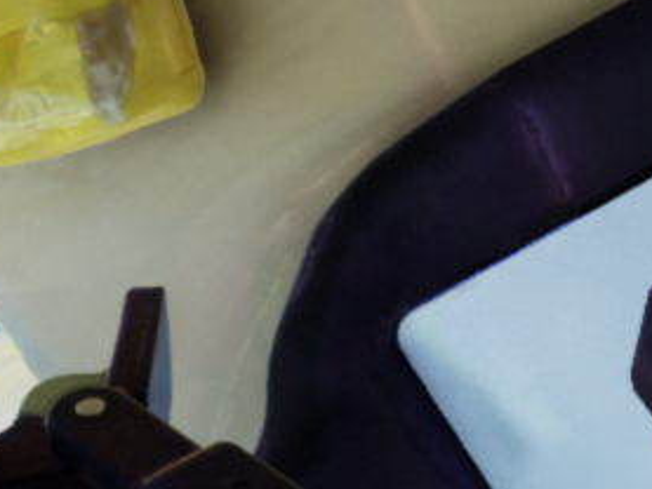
I'd like to know the distance between pixel <342, 179> and pixel <349, 22>. Give it in millimeters. Approx. 44 millimeters
what is distance of pixel <349, 22> to the camera
Give it in millimeters. Approx. 256 millimeters
In this picture, how far from the camera is pixel <342, 179>? Give it in millimeters. Approx. 266 millimeters
Tell me how far into the scene pixel <382, 142> sits, measured from the camera. Give it in millimeters. Approx. 262 millimeters
Is pixel <165, 102> less than 400 millimeters from the camera? (yes/no) Yes
